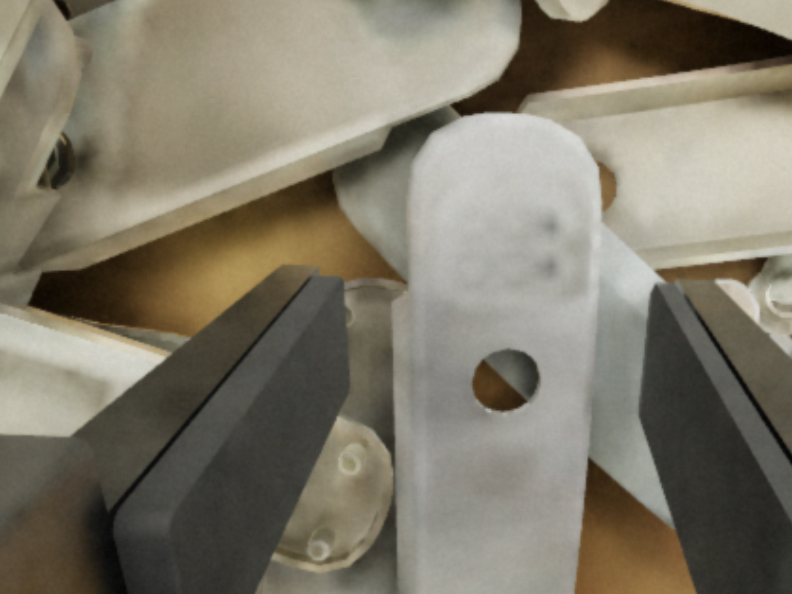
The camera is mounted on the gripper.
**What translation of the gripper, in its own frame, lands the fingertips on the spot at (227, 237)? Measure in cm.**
Approximately 4.6 cm left, 0.0 cm up and 4.1 cm forward.

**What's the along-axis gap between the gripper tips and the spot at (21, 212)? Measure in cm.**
0.7 cm ahead.

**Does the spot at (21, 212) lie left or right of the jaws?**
Left!

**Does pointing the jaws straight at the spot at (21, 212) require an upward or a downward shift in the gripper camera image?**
It's up.

